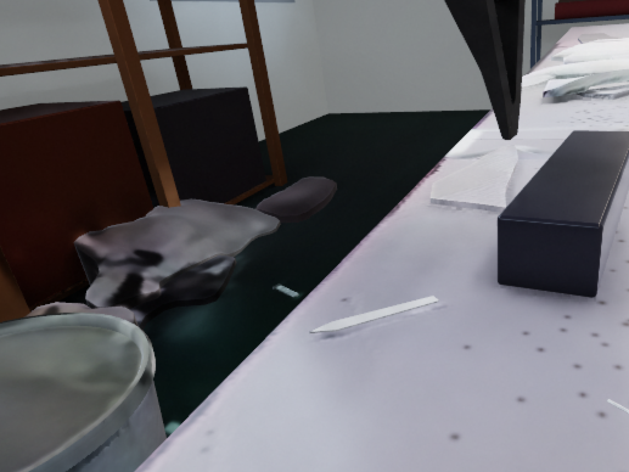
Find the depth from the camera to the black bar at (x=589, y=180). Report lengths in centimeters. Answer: ~19 centimeters
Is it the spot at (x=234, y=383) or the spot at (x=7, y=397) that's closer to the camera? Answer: the spot at (x=234, y=383)
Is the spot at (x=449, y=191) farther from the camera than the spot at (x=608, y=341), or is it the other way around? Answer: the spot at (x=449, y=191)
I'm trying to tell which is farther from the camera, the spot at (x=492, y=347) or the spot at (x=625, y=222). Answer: the spot at (x=625, y=222)
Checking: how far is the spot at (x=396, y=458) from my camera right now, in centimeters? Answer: ~11 centimeters
